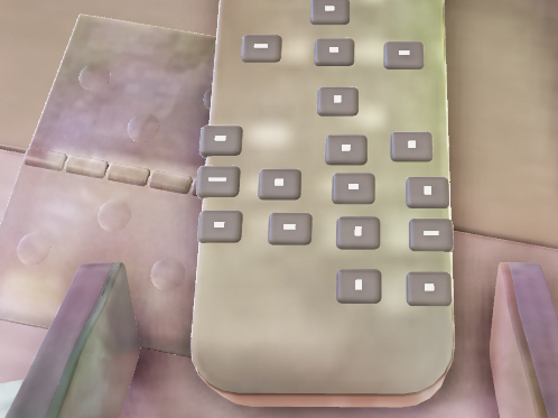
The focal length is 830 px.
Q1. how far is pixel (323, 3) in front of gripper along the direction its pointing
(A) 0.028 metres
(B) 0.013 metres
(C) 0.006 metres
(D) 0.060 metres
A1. (A) 0.028 metres

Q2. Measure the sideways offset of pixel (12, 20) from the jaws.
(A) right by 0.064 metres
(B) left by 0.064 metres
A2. (B) left by 0.064 metres

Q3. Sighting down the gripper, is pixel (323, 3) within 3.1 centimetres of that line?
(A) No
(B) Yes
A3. (A) No

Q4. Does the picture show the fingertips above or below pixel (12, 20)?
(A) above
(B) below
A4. (B) below

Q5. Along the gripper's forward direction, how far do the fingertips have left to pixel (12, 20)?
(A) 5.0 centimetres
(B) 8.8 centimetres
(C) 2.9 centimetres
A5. (A) 5.0 centimetres

